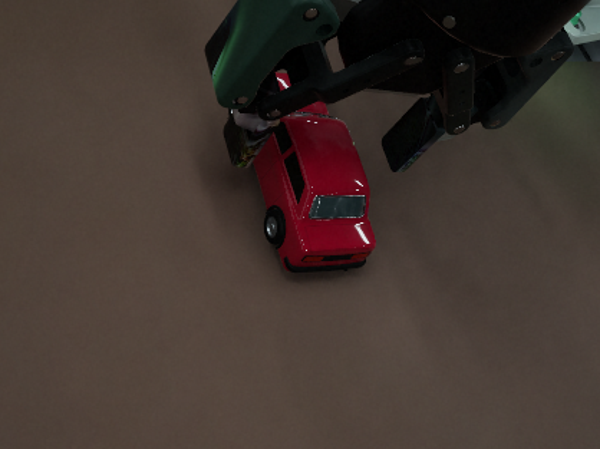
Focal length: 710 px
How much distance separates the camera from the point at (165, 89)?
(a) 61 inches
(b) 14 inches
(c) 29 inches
(b) 14 inches
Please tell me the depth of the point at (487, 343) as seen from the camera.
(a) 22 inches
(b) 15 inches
(b) 15 inches
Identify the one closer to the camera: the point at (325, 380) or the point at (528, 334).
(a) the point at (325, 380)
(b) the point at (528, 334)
(a) the point at (325, 380)
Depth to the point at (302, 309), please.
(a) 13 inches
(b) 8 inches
(a) 13 inches
